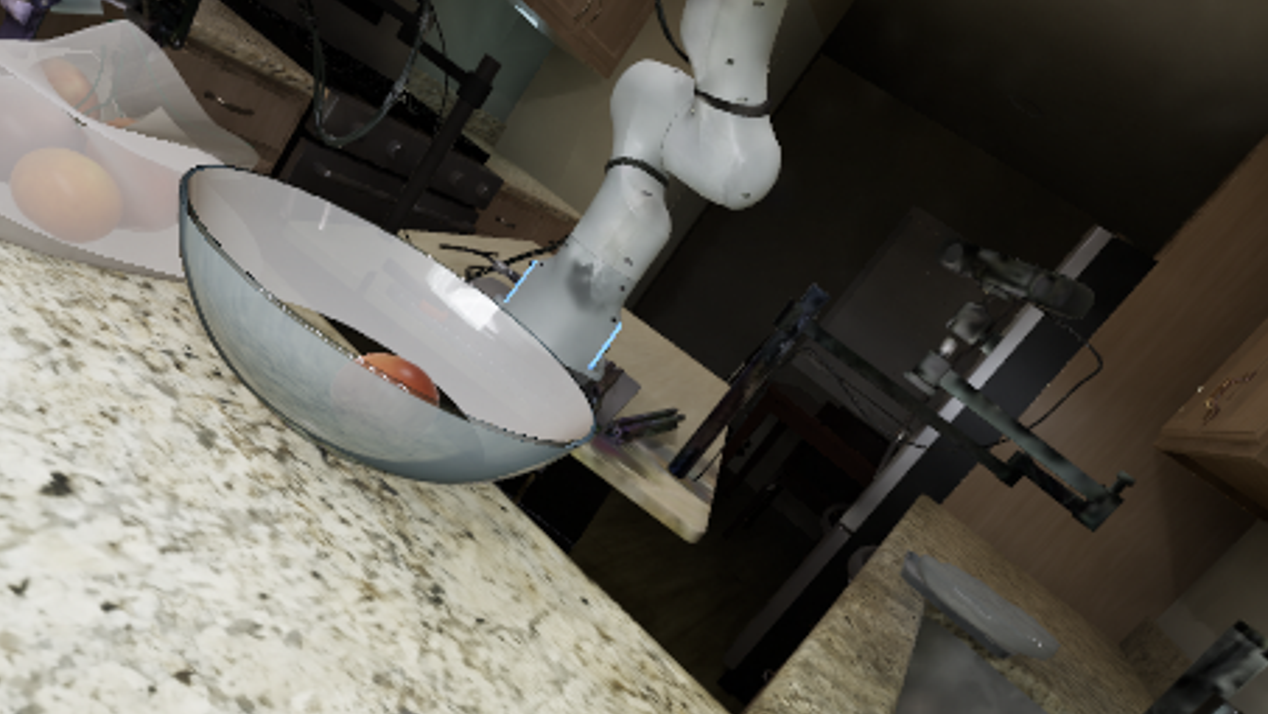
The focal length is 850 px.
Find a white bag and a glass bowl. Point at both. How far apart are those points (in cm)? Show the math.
White bag: pixel (37, 152), depth ≈ 50.0 cm
Glass bowl: pixel (239, 233), depth ≈ 57.1 cm
Offset in the image plane ≈ 9.6 cm
Depth offset = 57.1 − 50.0 = 7.1 cm
Total distance = √(offset in the image plane² + depth offset²) = √(9.6² + 7.1²) = 11.9 cm
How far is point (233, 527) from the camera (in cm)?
41.5
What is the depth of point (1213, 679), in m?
1.310
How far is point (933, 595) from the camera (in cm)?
125.6
